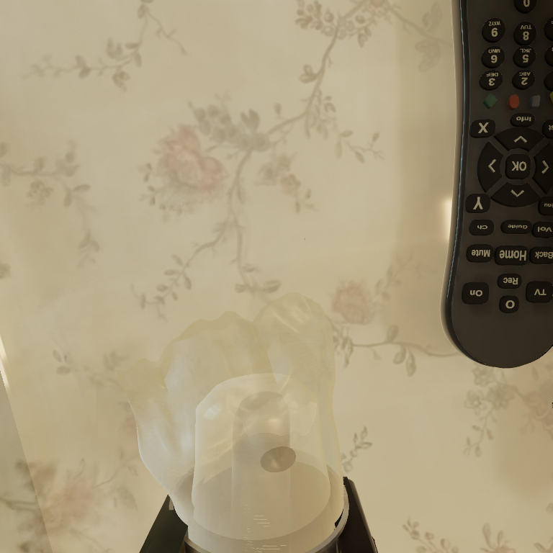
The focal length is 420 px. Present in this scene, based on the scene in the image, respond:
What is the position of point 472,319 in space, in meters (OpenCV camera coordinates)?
(0.086, 0.019, 0.183)

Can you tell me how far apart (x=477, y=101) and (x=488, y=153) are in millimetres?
22

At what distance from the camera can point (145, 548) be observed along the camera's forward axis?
0.074 m

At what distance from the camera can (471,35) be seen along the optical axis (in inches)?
6.82

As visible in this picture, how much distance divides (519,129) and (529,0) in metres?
0.053

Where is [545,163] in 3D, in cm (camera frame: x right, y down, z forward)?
(11.2, -4.7, 17.4)

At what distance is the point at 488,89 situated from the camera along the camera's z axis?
173 millimetres

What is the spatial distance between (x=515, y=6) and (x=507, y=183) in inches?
2.85

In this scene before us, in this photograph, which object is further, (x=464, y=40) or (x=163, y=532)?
(x=464, y=40)

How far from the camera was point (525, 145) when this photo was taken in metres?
0.174

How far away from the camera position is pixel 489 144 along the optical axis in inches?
6.86

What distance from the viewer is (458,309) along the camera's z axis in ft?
0.600

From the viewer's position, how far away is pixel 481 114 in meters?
0.175

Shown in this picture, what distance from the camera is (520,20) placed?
0.567 ft

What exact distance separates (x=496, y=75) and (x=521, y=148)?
0.104 ft

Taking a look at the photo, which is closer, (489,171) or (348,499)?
(348,499)
